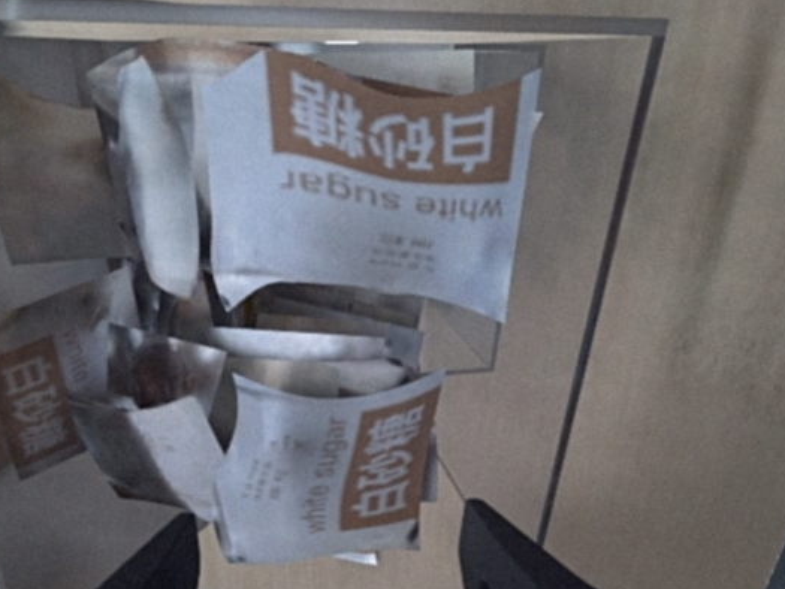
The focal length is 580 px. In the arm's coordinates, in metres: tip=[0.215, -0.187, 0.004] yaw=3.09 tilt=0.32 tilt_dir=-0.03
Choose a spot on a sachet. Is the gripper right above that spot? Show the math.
Sachet: pixel (332, 449)
Going straight down, the gripper lands at: (366, 446)
Gap right in the picture ≈ -0.008 m
Gap up in the picture ≈ 0.000 m
Picture right, in the arm's axes = (cos(yaw), sin(yaw)) = (cos(3.09), sin(3.09)) = (-0.999, 0.052)
Picture up, in the arm's axes = (-sin(yaw), cos(yaw)) = (-0.052, -0.999)
Move = gap right × picture right + gap up × picture up = -0.008 × (-0.999, 0.052) + 0.000 × (-0.052, -0.999) = (0.008, 0.000) m
New position = tip + move = (0.215, -0.187) + (0.008, 0.000) = (0.223, -0.187) m
Length of the move = √(0.008² + 0.000²) = 0.008 m
Lined up (within 0.02 m)? 0.008 < 0.02, so yes
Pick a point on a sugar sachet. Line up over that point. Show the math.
Sugar sachet: pixel (160, 162)
Going straight down, the gripper lands at: (366, 446)
Gap right in the picture ≈ -0.046 m
Gap up in the picture ≈ 0.063 m
Picture right, in the arm's axes = (cos(yaw), sin(yaw)) = (cos(3.09), sin(3.09)) = (-0.999, 0.052)
Picture up, in the arm's axes = (-sin(yaw), cos(yaw)) = (-0.052, -0.999)
Move = gap right × picture right + gap up × picture up = -0.046 × (-0.999, 0.052) + 0.063 × (-0.052, -0.999) = (0.043, -0.065) m
New position = tip + move = (0.215, -0.187) + (0.043, -0.065) = (0.258, -0.252) m
Length of the move = √(0.043² + (-0.065)²) = 0.078 m
Lined up already (within 0.02 m)? 0.078 ≥ 0.02, so no
